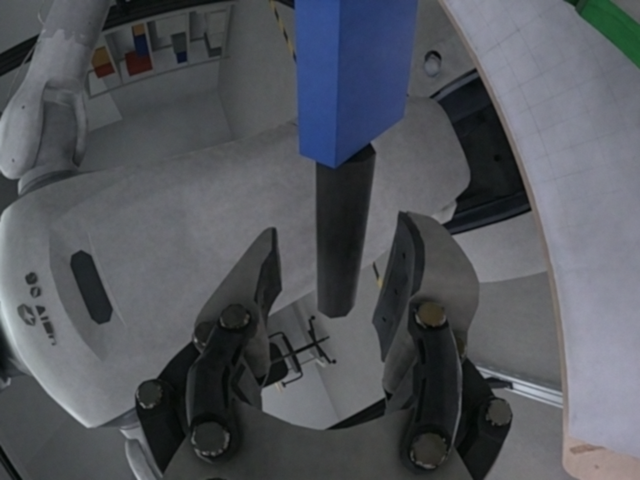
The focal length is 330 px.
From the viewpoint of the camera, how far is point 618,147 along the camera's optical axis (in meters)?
0.147

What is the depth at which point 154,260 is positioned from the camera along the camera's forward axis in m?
0.272

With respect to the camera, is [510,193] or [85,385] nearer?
[85,385]

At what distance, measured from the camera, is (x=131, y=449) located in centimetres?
30.0

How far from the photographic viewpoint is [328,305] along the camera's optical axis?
6.23 inches

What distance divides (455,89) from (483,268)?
0.410m

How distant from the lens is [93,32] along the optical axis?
0.994 ft

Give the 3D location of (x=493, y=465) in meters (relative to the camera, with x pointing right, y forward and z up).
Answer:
(0.042, 0.058, -0.055)

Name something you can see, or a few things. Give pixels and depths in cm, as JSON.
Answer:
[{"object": "knife", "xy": [337, 266], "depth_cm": 13.6}, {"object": "blue rectangular block", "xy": [369, 53], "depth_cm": 8.1}]

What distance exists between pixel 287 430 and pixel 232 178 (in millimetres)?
289

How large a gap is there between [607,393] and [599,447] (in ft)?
0.341

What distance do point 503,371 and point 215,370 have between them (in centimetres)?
145.0

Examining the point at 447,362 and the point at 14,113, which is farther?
the point at 14,113

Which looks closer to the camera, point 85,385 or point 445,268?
point 445,268

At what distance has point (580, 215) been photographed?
193 millimetres

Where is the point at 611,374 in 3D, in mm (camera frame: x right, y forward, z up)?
(253, 184, -117)

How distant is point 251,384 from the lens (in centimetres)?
8.2

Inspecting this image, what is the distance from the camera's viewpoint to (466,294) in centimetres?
7.9
